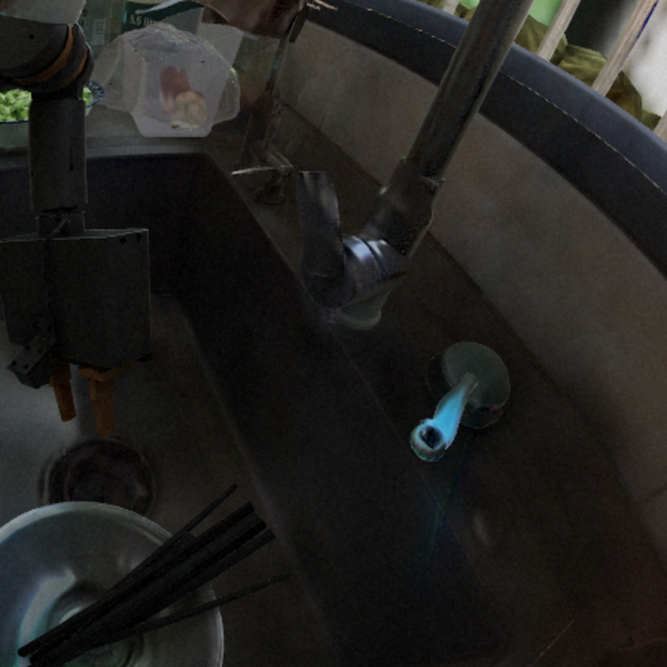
Determine the distance from the black chopstick at [157, 624] to the silver tap handle at [344, 277].
278 mm
From the camera, how far is the black chopstick at [157, 624]?
258 mm
Find the distance between the point at [17, 209] and the point at [237, 498].
403 mm
